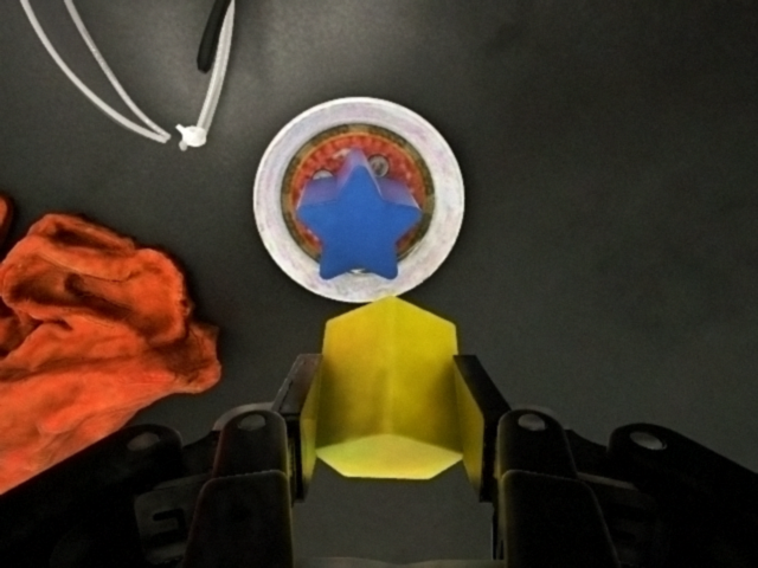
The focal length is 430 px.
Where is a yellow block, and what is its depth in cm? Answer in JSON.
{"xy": [373, 369], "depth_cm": 11.0}
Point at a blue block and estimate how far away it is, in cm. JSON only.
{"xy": [355, 212], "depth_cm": 14.6}
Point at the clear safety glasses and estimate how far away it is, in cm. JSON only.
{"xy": [85, 69], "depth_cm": 15.3}
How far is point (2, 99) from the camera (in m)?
0.164
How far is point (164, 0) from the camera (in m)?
0.154
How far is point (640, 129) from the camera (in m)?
0.185
